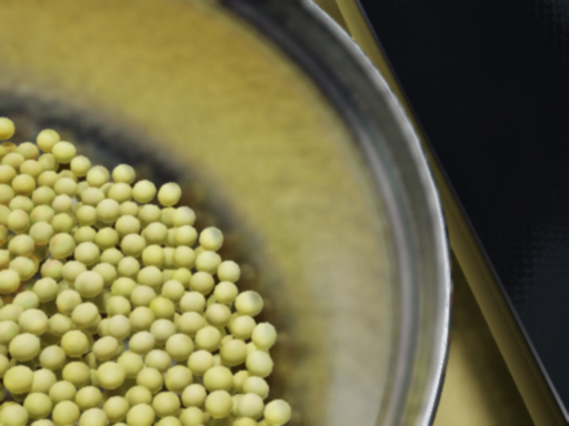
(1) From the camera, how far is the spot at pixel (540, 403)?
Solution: 0.267 m
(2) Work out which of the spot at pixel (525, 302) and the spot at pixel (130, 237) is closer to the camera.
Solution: the spot at pixel (525, 302)
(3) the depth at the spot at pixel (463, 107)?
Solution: 0.323 m
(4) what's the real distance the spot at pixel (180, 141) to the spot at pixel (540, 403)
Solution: 0.135 m
